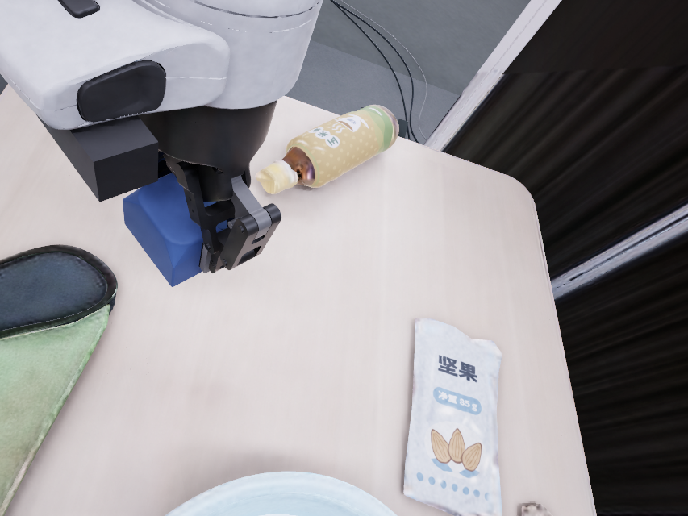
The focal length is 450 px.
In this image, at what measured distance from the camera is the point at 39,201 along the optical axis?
43.7 cm

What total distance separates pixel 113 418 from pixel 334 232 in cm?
29.4

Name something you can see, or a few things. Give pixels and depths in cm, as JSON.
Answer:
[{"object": "yellow tea bottle", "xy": [336, 139], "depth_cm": 53.2}]

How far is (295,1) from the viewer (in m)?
0.168

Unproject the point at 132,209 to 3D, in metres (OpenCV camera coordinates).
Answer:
(-0.147, -0.034, 0.319)

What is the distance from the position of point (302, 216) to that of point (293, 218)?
13mm

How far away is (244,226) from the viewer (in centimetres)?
25.2

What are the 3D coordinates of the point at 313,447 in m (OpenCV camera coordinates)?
(-0.028, 0.176, 0.418)

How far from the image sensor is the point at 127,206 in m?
0.325

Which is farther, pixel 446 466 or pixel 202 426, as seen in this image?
pixel 446 466

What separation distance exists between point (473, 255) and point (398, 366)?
20.9 centimetres

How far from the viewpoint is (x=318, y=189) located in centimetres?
56.7

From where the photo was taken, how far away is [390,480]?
42.9 centimetres

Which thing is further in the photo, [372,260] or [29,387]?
[372,260]

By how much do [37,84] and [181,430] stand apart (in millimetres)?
315

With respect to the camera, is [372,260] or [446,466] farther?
[372,260]

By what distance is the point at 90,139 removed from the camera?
0.559ft

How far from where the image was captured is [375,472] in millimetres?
427
